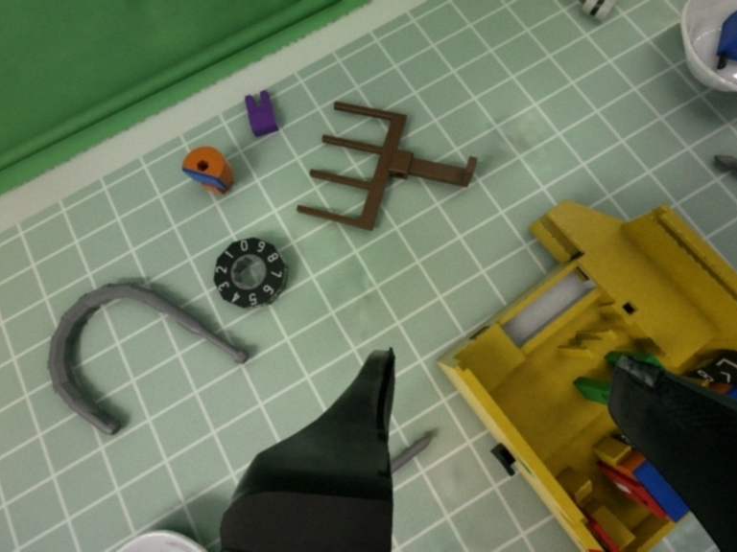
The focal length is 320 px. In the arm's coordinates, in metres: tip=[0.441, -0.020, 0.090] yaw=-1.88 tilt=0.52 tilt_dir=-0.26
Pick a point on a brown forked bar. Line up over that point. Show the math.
Brown forked bar: at (389, 152)
Going straight down, the gripper lands at: (431, 349)
Error right in the picture ~ -0.045 m
Error up in the picture ~ 0.189 m
Picture right, in the arm's axes = (cos(yaw), sin(yaw)) = (cos(-1.88), sin(-1.88)) = (-0.304, -0.953)
Picture up, in the arm's axes = (-sin(yaw), cos(yaw)) = (0.953, -0.304)
Move = error right * picture right + error up * picture up = -0.045 * (-0.304, -0.953) + 0.189 * (0.953, -0.304) = (0.194, -0.015) m
New position = tip + move = (0.441, -0.020) + (0.194, -0.015) = (0.635, -0.035) m
Distance to move = sqrt(0.194**2 + (-0.015)**2) = 0.195 m
Lined up to begin with (within 0.02 m)? 0.195 >= 0.02, so no
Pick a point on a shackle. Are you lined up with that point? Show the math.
Shackle: at (66, 381)
Going straight down, the gripper lands at: (431, 349)
Error right in the picture ~ -0.329 m
Error up in the picture ~ -0.043 m
Picture right, in the arm's axes = (cos(yaw), sin(yaw)) = (cos(-1.88), sin(-1.88)) = (-0.304, -0.953)
Picture up, in the arm's axes = (-sin(yaw), cos(yaw)) = (0.953, -0.304)
Move = error right * picture right + error up * picture up = -0.329 * (-0.304, -0.953) + (-0.043) * (0.953, -0.304) = (0.059, 0.327) m
New position = tip + move = (0.441, -0.020) + (0.059, 0.327) = (0.500, 0.307) m
Distance to move = sqrt(0.059**2 + 0.327**2) = 0.332 m
Lined up (within 0.02 m)? 0.332 >= 0.02, so no
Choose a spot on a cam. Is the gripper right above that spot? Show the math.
Cam: at (221, 171)
Going straight down, the gripper lands at: (431, 349)
Error right in the picture ~ -0.199 m
Error up in the picture ~ 0.154 m
Picture right, in the arm's axes = (cos(yaw), sin(yaw)) = (cos(-1.88), sin(-1.88)) = (-0.304, -0.953)
Picture up, in the arm's axes = (-sin(yaw), cos(yaw)) = (0.953, -0.304)
Move = error right * picture right + error up * picture up = -0.199 * (-0.304, -0.953) + 0.154 * (0.953, -0.304) = (0.207, 0.143) m
New position = tip + move = (0.441, -0.020) + (0.207, 0.143) = (0.648, 0.123) m
Distance to move = sqrt(0.207**2 + 0.143**2) = 0.252 m
Lined up (within 0.02 m)? 0.252 >= 0.02, so no
